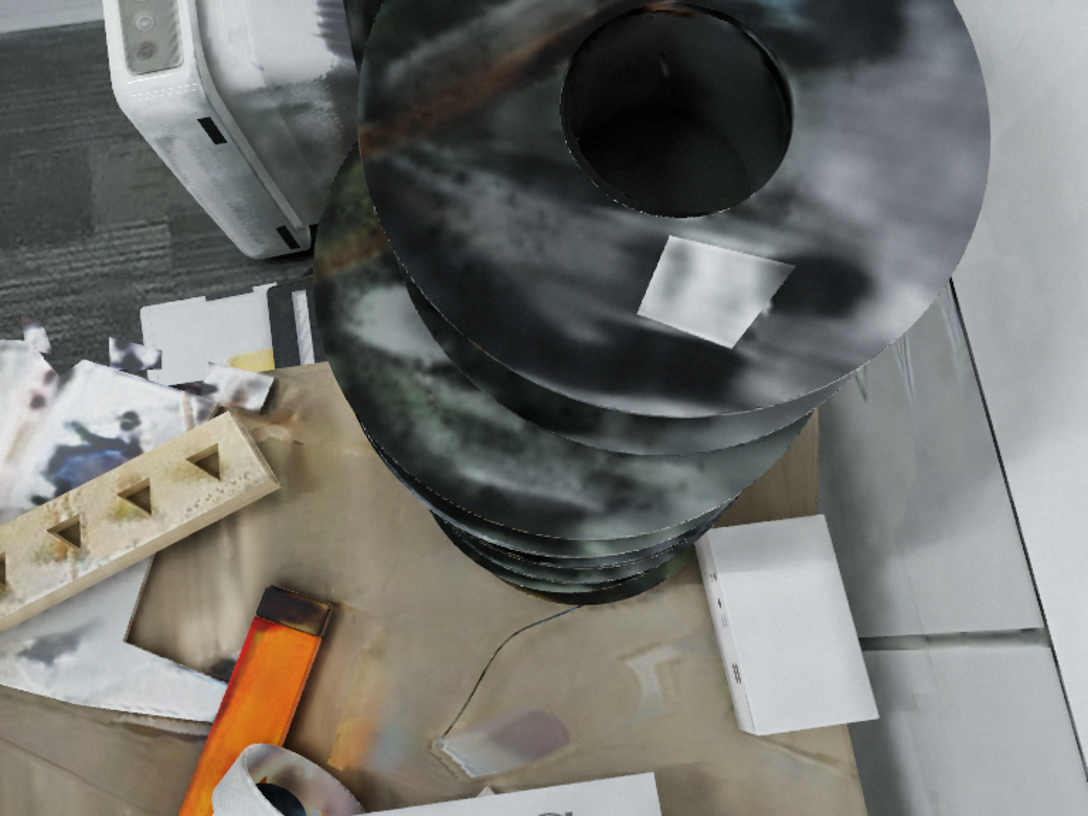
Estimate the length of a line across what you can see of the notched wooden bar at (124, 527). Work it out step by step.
Real span ≈ 6.3 cm
Opposite edges: (98, 476), (141, 559)
Span in pixels = √((141 - 98)² + (559 - 476)²) = 93 px
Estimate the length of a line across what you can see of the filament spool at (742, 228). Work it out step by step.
Real span ≈ 18.1 cm
Opposite edges: (382, 228), (974, 228)
Span in pixels = 974 - 382 = 592 px
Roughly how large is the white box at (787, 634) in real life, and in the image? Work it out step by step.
Real span ≈ 12.7 cm
Opposite edges: (760, 522), (810, 727)
Span in pixels = √((810 - 760)² + (727 - 522)²) = 211 px
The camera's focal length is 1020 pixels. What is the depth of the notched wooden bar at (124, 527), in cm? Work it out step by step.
Distance = focal length · real span / span in pixels = 1020 · 6.3 / 93 = 69.1 cm
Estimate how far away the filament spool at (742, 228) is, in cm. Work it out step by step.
Distance = focal length · real span / span in pixels = 1020 · 18.1 / 592 = 31.2 cm
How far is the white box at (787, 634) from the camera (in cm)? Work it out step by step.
Distance = focal length · real span / span in pixels = 1020 · 12.7 / 211 = 61.4 cm
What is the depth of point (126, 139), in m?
1.538
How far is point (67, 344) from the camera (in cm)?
146.0
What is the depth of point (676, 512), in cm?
36.1
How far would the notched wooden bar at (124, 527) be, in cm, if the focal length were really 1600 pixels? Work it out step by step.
Distance = focal length · real span / span in pixels = 1600 · 6.3 / 93 = 108.4 cm
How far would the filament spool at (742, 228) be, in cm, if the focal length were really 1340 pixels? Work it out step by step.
Distance = focal length · real span / span in pixels = 1340 · 18.1 / 592 = 41.0 cm
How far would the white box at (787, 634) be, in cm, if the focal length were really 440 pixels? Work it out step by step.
Distance = focal length · real span / span in pixels = 440 · 12.7 / 211 = 26.5 cm
